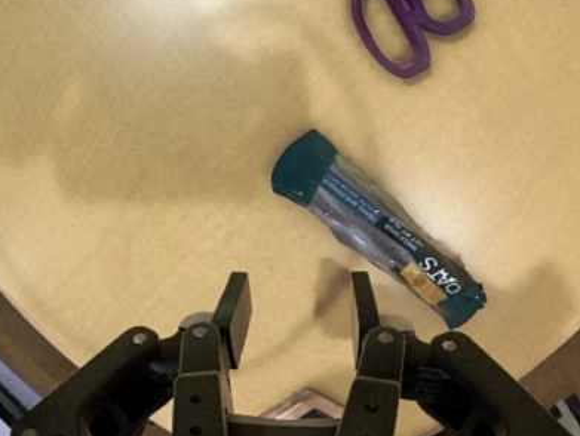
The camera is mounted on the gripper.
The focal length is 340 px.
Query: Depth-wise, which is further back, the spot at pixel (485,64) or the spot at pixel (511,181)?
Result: the spot at pixel (511,181)
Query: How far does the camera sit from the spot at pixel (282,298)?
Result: 9.3 in
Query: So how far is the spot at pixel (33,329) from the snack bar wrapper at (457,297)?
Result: 78.2 in
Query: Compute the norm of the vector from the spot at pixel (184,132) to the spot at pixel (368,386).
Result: 6.9 in
